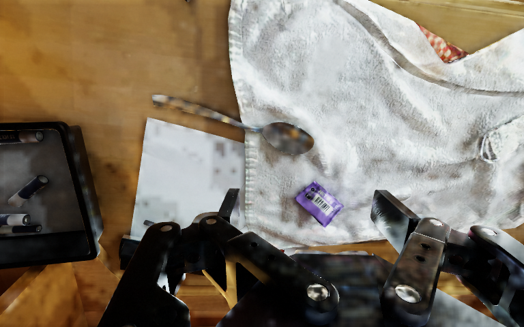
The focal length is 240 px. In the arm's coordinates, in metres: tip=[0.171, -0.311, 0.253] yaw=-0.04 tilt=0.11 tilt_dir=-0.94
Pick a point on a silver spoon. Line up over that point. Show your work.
Silver spoon: pixel (286, 131)
Where the gripper would land: (274, 131)
Gap right in the picture ~ 0.016 m
Gap up in the picture ~ 0.000 m
Picture right, in the arm's axes = (cos(yaw), sin(yaw)) = (cos(-0.04), sin(-0.04)) = (0.999, -0.040)
Picture up, in the arm's axes = (-sin(yaw), cos(yaw)) = (0.040, 0.999)
Move = gap right * picture right + gap up * picture up = 0.016 * (0.999, -0.040) + 0.000 * (0.040, 0.999) = (0.016, -0.001) m
Goal = tip + move = (0.171, -0.311) + (0.016, -0.001) = (0.187, -0.312) m
Length of the move = sqrt(0.016**2 + (-0.001)**2) = 0.016 m
Already lined up (within 0.02 m)? 0.016 < 0.02, so yes
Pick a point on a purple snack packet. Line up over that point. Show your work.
Purple snack packet: pixel (319, 206)
Where the gripper would land: (274, 131)
Gap right in the picture ~ 0.067 m
Gap up in the picture ~ -0.109 m
Picture right, in the arm's axes = (cos(yaw), sin(yaw)) = (cos(-0.04), sin(-0.04)) = (0.999, -0.040)
Picture up, in the arm's axes = (-sin(yaw), cos(yaw)) = (0.040, 0.999)
Move = gap right * picture right + gap up * picture up = 0.067 * (0.999, -0.040) + (-0.109) * (0.040, 0.999) = (0.063, -0.112) m
Goal = tip + move = (0.171, -0.311) + (0.063, -0.112) = (0.234, -0.423) m
Length of the move = sqrt(0.063**2 + (-0.112)**2) = 0.129 m
Already lined up (within 0.02 m)? 0.129 >= 0.02, so no
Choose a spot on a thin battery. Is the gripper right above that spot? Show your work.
Thin battery: pixel (30, 229)
Where the gripper would land: (274, 131)
Gap right in the picture ~ -0.321 m
Gap up in the picture ~ -0.119 m
Picture right, in the arm's axes = (cos(yaw), sin(yaw)) = (cos(-0.04), sin(-0.04)) = (0.999, -0.040)
Picture up, in the arm's axes = (-sin(yaw), cos(yaw)) = (0.040, 0.999)
Move = gap right * picture right + gap up * picture up = -0.321 * (0.999, -0.040) + (-0.119) * (0.040, 0.999) = (-0.325, -0.106) m
Goal = tip + move = (0.171, -0.311) + (-0.325, -0.106) = (-0.154, -0.417) m
Length of the move = sqrt((-0.325)**2 + (-0.106)**2) = 0.342 m
Lined up (within 0.02 m)? 0.342 >= 0.02, so no
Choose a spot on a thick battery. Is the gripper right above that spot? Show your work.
Thick battery: pixel (17, 219)
Where the gripper would land: (274, 131)
Gap right in the picture ~ -0.329 m
Gap up in the picture ~ -0.102 m
Picture right, in the arm's axes = (cos(yaw), sin(yaw)) = (cos(-0.04), sin(-0.04)) = (0.999, -0.040)
Picture up, in the arm's axes = (-sin(yaw), cos(yaw)) = (0.040, 0.999)
Move = gap right * picture right + gap up * picture up = -0.329 * (0.999, -0.040) + (-0.102) * (0.040, 0.999) = (-0.333, -0.089) m
Goal = tip + move = (0.171, -0.311) + (-0.333, -0.089) = (-0.162, -0.400) m
Length of the move = sqrt((-0.333)**2 + (-0.089)**2) = 0.345 m
Lined up (within 0.02 m)? 0.345 >= 0.02, so no
